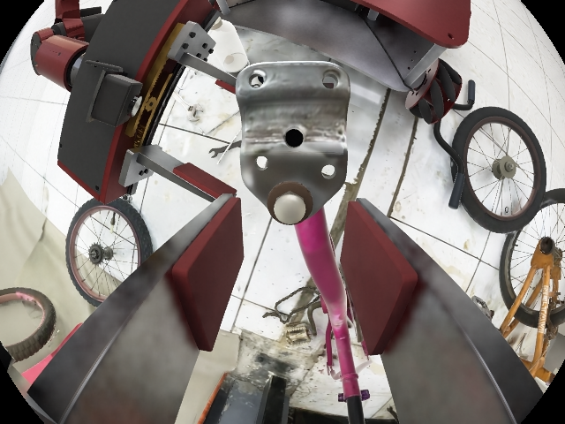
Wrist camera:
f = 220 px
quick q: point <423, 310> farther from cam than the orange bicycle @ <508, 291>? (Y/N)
N
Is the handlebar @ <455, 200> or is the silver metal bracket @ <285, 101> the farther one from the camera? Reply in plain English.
The more distant is the handlebar.
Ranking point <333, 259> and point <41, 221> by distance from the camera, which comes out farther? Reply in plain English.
It's point <41, 221>.
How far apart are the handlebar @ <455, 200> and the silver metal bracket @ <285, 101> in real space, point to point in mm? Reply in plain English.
That's roughly 580 millimetres.
